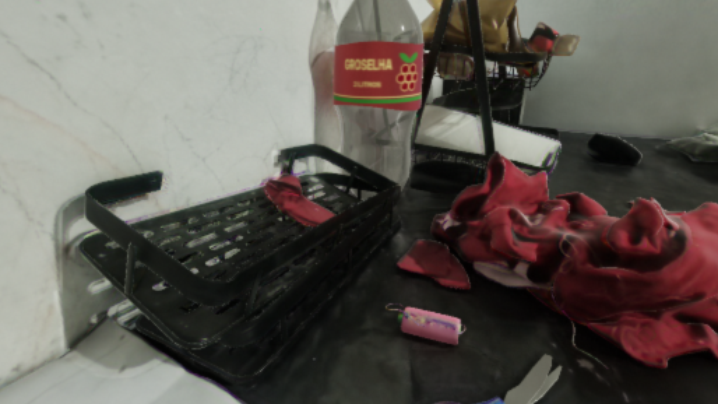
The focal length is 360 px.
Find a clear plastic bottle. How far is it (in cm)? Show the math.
Location: (389, 52)
Edge pixels: (333, 69), (423, 73)
Apparent size = √((423 - 333)² + (73 - 69)²) = 90 px
Actual size ≈ 11.6 cm
Distance = focal length × actual size / apparent size = 360 × 11.6 / 90 = 46.4 cm
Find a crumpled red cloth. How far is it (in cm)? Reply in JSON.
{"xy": [679, 267], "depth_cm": 25.7}
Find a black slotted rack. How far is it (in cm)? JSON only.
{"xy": [250, 337], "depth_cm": 24.0}
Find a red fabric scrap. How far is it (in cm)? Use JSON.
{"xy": [306, 211], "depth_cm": 39.8}
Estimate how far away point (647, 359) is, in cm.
26.1
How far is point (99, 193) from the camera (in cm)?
25.0
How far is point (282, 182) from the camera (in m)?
0.419
